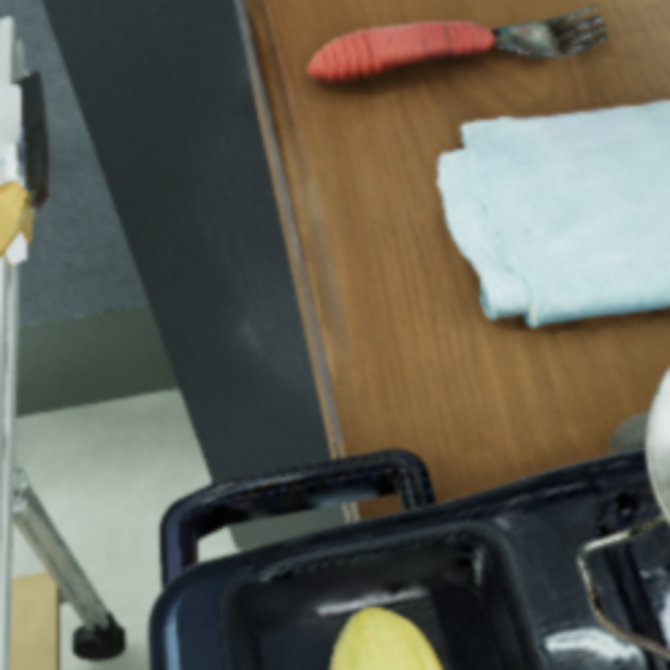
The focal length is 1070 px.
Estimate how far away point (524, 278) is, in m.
0.39
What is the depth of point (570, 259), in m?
0.39
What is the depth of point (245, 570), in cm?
29.2
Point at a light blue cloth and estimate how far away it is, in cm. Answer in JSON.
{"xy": [579, 240], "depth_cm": 39.6}
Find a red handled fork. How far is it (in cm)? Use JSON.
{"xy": [340, 61], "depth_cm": 46.5}
